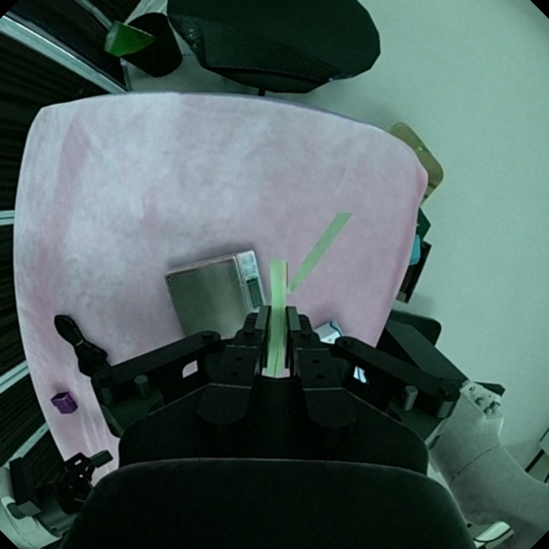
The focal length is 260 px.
distance camera to the green wedge seen at (x=116, y=43) (cm):
53
the surface at (x=45, y=114) depth from viewpoint (cm):
28
distant one of the purple box seen at (x=65, y=400), the surface at (x=384, y=268):
purple box seen at (x=65, y=400)
est. distance the green wedge seen at (x=116, y=43) to the surface at (x=203, y=47) (cm):
43
